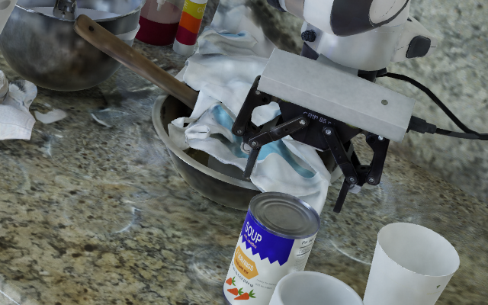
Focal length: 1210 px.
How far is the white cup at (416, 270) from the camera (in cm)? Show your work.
Actual size ≈ 8.0 cm
Edge pixels: (372, 260), (451, 278)
Apparent size = √((451 − 372)² + (278 − 260)²) = 81 px
Distance = focal length × actual size ÷ apparent size = 1210 × 8.0 ÷ 81 = 119.5 cm
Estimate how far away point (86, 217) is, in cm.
131.5
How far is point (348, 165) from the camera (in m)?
1.157
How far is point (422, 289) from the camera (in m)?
1.203
